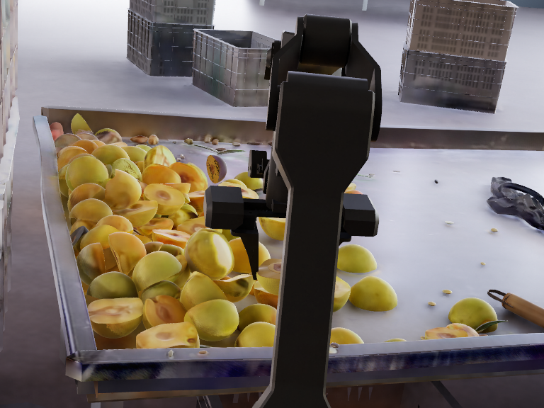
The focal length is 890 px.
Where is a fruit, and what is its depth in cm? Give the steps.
Pixel: (200, 248)
Opposite edges: (186, 246), (234, 262)
Span in the image = √((234 − 186)² + (262 − 246)²) = 51 px
Actual span ≈ 6.5 cm
Depth = focal length × actual span ÷ span in the image = 890 × 6.5 ÷ 51 = 113.4 cm
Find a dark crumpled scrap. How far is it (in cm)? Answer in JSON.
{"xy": [521, 204], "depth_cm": 162.2}
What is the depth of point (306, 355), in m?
0.64
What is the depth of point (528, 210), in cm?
161.5
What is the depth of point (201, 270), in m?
1.13
